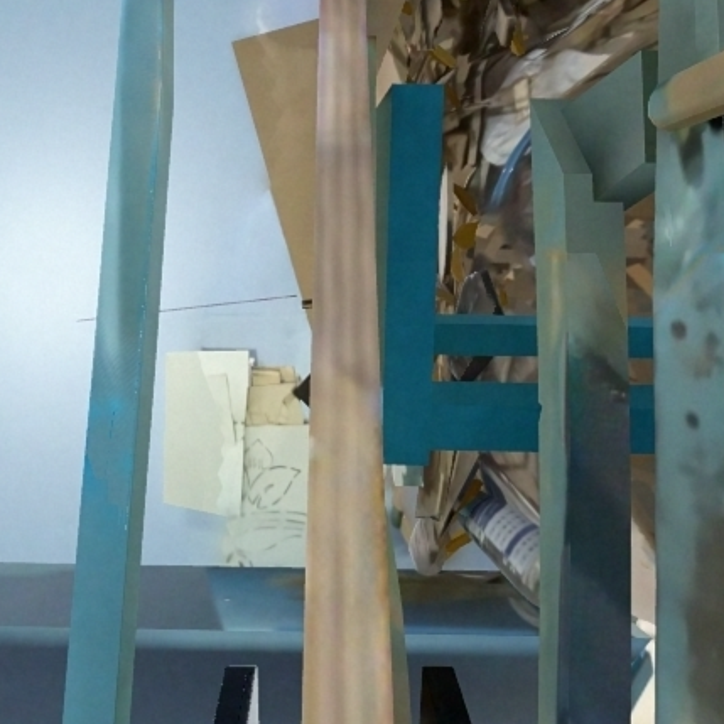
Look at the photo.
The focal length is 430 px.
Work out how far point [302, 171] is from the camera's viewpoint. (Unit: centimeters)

Around 157.1 cm.

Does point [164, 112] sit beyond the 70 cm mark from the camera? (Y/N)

N.

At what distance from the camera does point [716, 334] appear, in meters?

Around 0.232 m.

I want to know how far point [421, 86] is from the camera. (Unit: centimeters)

Around 28.5 cm.

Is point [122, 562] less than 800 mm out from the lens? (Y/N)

Y.

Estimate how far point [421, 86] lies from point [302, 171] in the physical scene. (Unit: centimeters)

Around 142.2 cm.

